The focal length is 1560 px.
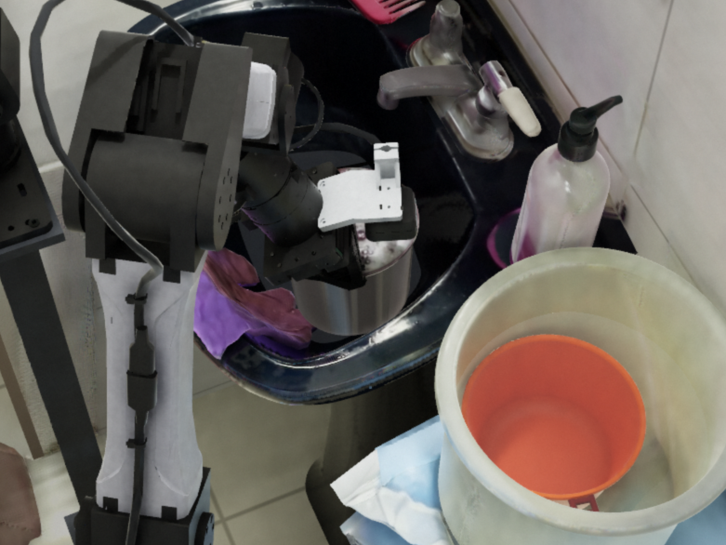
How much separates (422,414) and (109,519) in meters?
0.768

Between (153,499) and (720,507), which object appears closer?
(153,499)

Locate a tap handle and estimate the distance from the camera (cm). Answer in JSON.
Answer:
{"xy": [518, 112], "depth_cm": 132.2}

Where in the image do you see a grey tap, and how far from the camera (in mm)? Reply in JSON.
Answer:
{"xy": [486, 131], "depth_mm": 1384}

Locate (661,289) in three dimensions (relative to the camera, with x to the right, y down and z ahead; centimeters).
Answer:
(23.8, 1.4, 124.2)

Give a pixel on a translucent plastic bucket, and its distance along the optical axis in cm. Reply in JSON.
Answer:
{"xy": [626, 400], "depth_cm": 125.4}

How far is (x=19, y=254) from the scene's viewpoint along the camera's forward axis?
133.4 centimetres

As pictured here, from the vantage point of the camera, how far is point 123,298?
0.940 m

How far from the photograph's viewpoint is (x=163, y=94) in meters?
0.954

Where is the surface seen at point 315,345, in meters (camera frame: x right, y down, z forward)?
(-0.044, 0.068, 1.461)

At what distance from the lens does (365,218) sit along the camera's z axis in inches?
48.72

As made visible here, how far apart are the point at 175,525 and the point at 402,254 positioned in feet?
1.335

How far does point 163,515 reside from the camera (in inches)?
40.25

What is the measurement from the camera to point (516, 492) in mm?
1130

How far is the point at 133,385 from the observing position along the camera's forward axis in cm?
95.7

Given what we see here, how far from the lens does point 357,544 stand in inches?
53.74

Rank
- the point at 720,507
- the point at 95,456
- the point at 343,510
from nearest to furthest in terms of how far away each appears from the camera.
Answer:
the point at 720,507
the point at 95,456
the point at 343,510

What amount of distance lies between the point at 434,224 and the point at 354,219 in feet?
0.824

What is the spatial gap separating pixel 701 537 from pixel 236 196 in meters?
0.483

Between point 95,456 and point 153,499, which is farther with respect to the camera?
point 95,456
